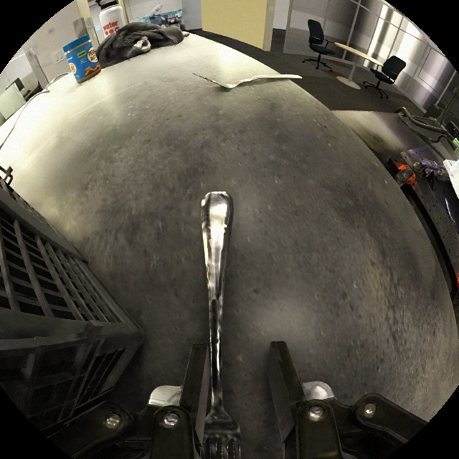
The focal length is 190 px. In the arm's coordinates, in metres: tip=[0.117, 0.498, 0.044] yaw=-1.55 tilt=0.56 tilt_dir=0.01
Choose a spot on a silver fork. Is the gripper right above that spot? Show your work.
Silver fork: at (217, 229)
Spot straight below the gripper: (238, 353)
Offset right in the image ≈ -0.012 m
Offset up in the image ≈ 0.069 m
Image right, in the arm's axes = (cos(yaw), sin(yaw)) = (cos(-1.55), sin(-1.55)) = (0.021, -1.000)
Image up, in the arm's axes = (-sin(yaw), cos(yaw)) = (1.000, 0.021)
Move = offset right * image right + offset up * image up = -0.012 * (0.021, -1.000) + 0.069 * (1.000, 0.021) = (0.069, 0.013) m
Target = tip + move = (0.117, 0.498) + (0.069, 0.013) = (0.186, 0.511) m
Distance to move = sqrt(0.069^2 + 0.013^2) = 0.070 m
Lined up (within 0.02 m)? 0.070 >= 0.02, so no
